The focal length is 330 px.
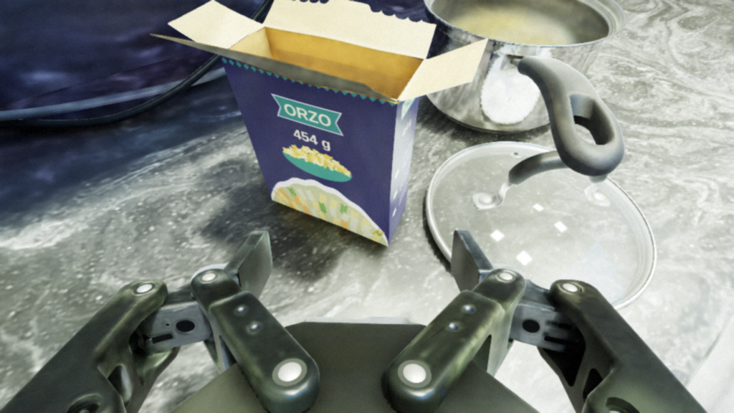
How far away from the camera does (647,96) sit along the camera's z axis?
0.382 metres

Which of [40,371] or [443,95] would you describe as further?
[443,95]

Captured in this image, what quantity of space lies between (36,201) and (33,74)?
0.194 m

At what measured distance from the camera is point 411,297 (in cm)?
22.6

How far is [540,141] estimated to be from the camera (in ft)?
1.087

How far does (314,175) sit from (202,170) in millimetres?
141

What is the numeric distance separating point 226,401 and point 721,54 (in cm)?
68.1

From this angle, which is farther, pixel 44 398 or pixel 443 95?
pixel 443 95

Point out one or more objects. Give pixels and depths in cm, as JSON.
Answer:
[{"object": "blue pasta box", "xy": [302, 74], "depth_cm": 14.4}, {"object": "black power cord", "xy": [188, 81], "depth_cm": 36.9}]

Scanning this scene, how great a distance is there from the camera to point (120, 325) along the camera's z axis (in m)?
0.089

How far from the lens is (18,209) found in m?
0.276

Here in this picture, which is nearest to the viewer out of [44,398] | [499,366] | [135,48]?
[44,398]

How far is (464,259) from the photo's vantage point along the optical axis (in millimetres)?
137

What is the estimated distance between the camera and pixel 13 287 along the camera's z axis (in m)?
0.231

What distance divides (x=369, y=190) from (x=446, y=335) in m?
0.139

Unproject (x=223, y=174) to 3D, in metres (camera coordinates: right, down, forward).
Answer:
(-0.132, -0.029, 0.302)

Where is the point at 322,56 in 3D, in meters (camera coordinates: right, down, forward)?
(-0.028, -0.095, 0.207)

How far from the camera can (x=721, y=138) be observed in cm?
33.4
